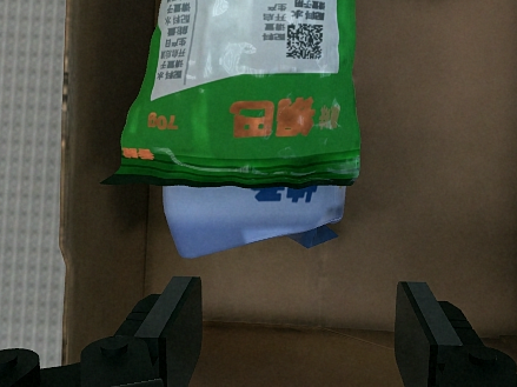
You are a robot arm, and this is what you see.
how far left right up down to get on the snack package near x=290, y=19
left 0.4 cm and up 8.3 cm
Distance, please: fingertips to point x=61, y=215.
14.2 cm
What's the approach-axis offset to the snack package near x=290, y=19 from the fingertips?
9.7 cm
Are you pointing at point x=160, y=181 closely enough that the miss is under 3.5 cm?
no
